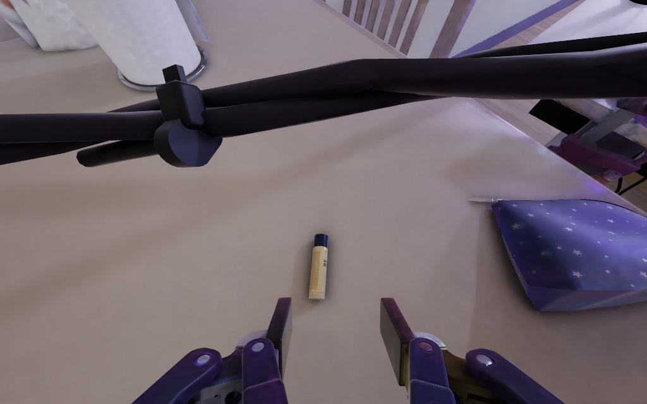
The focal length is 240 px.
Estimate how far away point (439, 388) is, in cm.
6.8
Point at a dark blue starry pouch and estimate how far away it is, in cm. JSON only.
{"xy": [576, 272], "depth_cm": 21.3}
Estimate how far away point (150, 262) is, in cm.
26.5
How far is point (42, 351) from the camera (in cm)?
22.2
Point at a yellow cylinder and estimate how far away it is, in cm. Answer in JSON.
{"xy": [316, 267], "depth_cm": 24.8}
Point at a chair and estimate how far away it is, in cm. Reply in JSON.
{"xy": [452, 25], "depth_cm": 51.6}
